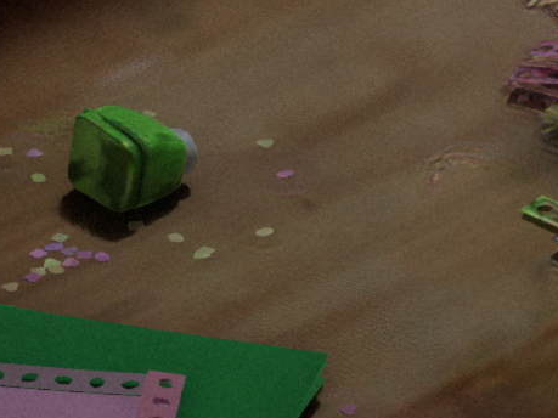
i need the depth for the green craft punch at pixel (136, 162)
Approximately 1.13m.
Could you work out the distance between the green craft punch at pixel (136, 162) and the pink punched paper at pixel (11, 378)?
Approximately 0.11m.
I'd like the distance from the camera to the pink punched paper at pixel (11, 378).
Approximately 1.05m.
How far back from the lens is point (127, 356)?
Approximately 1.06m.
How far off is point (37, 406) from whoever took this picture?
Approximately 1.04m.
Determine whether point (33, 343) is positioned at a distance of less than 1.7m from the camera. Return a boolean.
True
What is the depth value of point (193, 363)?
Approximately 1.06m.
How far away from the viewer does point (33, 321) sit?
Approximately 1.08m.
